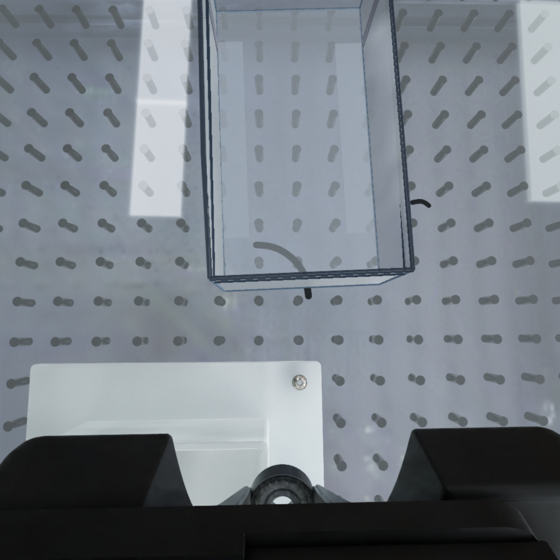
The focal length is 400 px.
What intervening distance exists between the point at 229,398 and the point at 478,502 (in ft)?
0.695

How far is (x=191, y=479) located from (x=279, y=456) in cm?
5.3

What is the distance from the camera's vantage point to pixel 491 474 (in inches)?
1.78

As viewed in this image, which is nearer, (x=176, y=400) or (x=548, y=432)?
(x=548, y=432)

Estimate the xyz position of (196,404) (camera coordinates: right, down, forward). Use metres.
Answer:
(-0.050, 0.074, 0.240)

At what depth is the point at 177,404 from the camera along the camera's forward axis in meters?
0.240

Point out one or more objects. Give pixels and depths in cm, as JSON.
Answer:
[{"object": "clear container", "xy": [314, 169], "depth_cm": 26.2}]

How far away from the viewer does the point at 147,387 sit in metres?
0.241

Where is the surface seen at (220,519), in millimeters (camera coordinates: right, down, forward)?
(-6, 23, 39)

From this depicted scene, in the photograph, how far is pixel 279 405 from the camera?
0.241 m

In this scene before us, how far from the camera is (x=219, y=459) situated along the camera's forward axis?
9.31 inches

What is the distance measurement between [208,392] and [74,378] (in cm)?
8.0

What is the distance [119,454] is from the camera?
4.8 cm

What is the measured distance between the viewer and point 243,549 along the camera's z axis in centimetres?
3.7

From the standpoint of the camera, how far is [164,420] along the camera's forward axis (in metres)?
0.236

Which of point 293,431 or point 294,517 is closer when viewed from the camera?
point 294,517

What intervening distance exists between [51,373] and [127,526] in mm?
238
